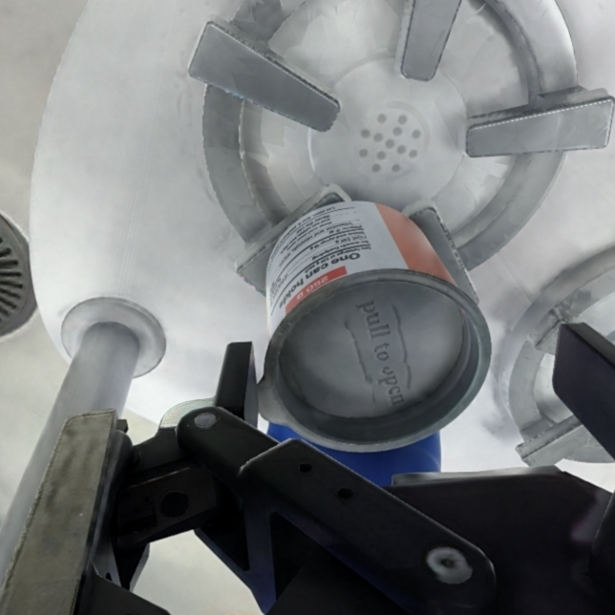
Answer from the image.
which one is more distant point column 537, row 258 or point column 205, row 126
Point column 537, row 258
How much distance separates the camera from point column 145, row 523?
About 11.0cm
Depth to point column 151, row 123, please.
About 20.2cm
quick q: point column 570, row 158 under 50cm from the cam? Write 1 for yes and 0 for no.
1
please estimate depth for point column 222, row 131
About 19.4cm
